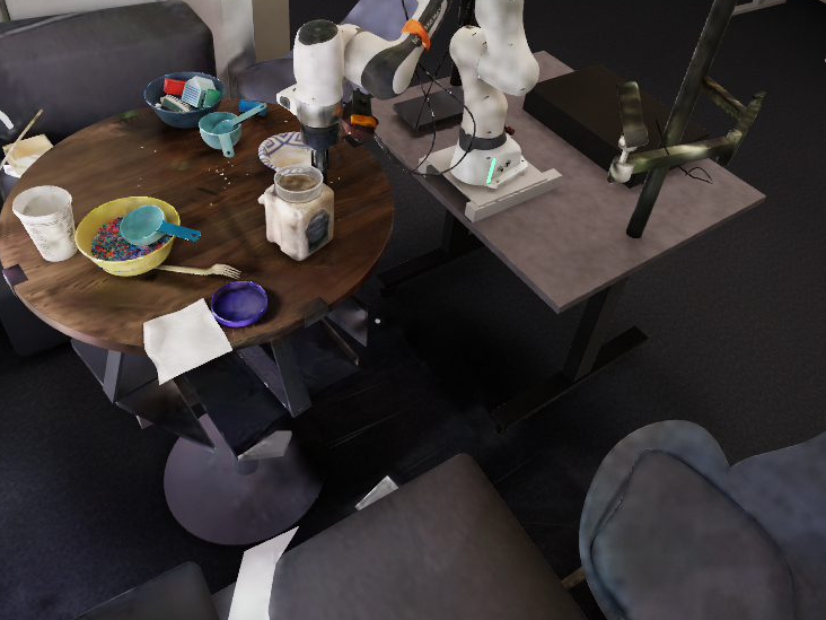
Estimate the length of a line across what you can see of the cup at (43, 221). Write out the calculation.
Physical span: about 13.4 cm
Edges: (40, 186), (48, 260)
Apparent span = sqrt((48 - 40)^2 + (260 - 186)^2) = 74 px
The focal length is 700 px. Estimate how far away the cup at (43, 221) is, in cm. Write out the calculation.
Distance from the camera = focal length * physical span / apparent span = 700 * 13.4 / 74 = 126.8 cm
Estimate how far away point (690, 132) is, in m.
2.139
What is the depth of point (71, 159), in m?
1.482
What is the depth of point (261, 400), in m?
1.566
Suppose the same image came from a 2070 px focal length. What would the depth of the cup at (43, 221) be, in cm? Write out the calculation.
Distance from the camera = focal length * physical span / apparent span = 2070 * 13.4 / 74 = 374.8 cm
